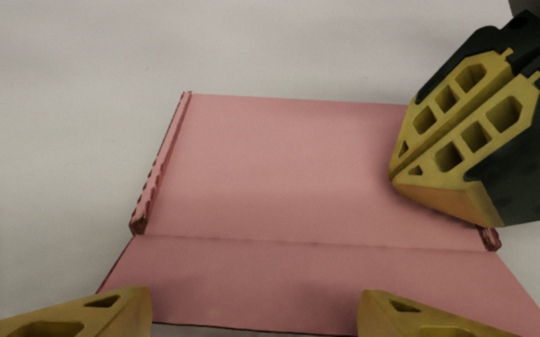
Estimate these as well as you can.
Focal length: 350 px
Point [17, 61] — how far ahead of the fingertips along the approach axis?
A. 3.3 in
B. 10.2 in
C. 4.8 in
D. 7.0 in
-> B.
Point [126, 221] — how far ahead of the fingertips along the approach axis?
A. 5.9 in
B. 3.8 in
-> B.
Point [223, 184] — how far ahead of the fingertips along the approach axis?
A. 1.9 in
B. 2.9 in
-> B.
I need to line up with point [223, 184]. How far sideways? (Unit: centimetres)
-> 1.7 cm left
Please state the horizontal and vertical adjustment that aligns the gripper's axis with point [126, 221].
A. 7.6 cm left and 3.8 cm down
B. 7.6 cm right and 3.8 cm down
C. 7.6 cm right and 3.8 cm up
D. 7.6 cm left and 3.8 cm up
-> A.
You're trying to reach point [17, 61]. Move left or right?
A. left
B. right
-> A.
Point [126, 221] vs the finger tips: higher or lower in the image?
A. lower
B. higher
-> B.
